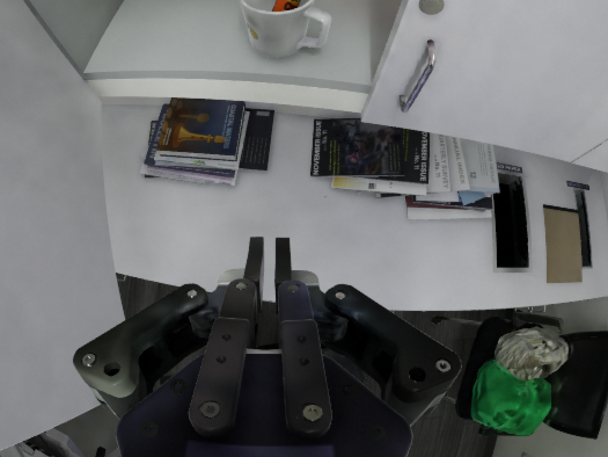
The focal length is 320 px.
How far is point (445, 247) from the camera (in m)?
0.85
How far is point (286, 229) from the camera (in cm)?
88.1
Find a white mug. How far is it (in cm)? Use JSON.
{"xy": [292, 29], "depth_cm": 35.0}
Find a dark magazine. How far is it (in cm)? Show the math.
Location: (371, 150)
Opposite edges: (312, 147), (402, 147)
Size in pixels = 402 − 312 = 90 px
Physical size ≈ 27.3 cm
Distance = focal length × physical size ÷ size in pixels = 320 × 27.3 ÷ 90 = 97.1 cm
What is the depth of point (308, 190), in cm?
91.7
